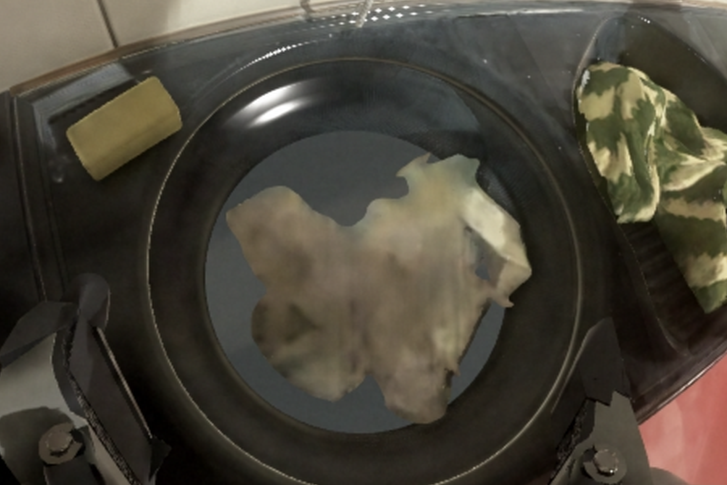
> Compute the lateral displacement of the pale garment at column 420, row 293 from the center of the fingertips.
3.2 in right
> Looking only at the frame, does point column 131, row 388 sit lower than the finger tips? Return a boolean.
true
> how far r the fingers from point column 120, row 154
12.1 in
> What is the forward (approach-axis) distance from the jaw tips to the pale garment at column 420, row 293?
11.4 in
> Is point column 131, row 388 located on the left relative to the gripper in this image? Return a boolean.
true
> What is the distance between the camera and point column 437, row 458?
17.7 in
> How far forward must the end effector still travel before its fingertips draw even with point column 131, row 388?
4.6 in
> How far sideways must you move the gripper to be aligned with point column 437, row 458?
3.8 in right
